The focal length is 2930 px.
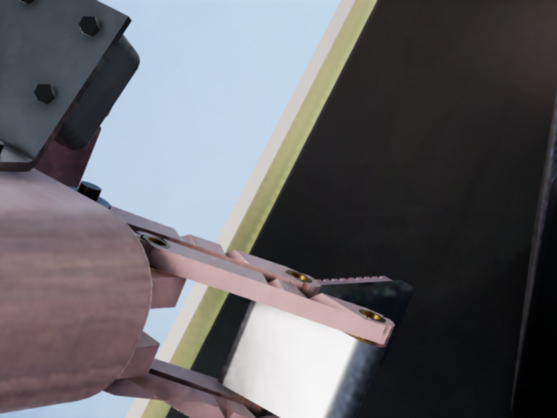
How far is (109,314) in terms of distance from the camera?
21.75 inches

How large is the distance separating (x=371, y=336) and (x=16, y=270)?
9.4 cm

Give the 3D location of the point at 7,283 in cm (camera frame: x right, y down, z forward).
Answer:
(-4.8, 1.3, 51.9)

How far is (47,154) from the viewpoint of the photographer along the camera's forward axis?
68.0 centimetres

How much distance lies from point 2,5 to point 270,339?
87 mm

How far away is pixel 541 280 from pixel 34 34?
0.196 m

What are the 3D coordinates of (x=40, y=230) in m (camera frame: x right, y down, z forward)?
(-0.043, 0.004, 0.537)

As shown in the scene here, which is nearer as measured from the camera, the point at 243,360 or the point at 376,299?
the point at 243,360

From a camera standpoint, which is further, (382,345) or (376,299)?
(376,299)

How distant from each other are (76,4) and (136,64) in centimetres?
1.9

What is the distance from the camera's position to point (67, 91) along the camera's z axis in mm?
568

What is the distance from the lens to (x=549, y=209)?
2.306ft

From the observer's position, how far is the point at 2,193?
545 millimetres

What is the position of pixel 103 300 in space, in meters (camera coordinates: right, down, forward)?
(-0.033, 0.017, 0.549)

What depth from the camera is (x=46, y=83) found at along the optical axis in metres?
0.570

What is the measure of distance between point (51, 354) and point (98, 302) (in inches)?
0.60

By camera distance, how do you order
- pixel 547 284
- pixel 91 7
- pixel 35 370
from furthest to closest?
pixel 547 284 > pixel 91 7 > pixel 35 370

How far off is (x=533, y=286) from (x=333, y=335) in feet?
0.491

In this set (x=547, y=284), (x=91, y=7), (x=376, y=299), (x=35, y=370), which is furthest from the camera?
(x=547, y=284)

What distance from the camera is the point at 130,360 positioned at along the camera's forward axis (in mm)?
578

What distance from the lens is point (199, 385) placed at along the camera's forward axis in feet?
1.962

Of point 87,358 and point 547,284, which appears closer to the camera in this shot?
point 87,358

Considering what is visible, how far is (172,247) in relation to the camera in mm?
581
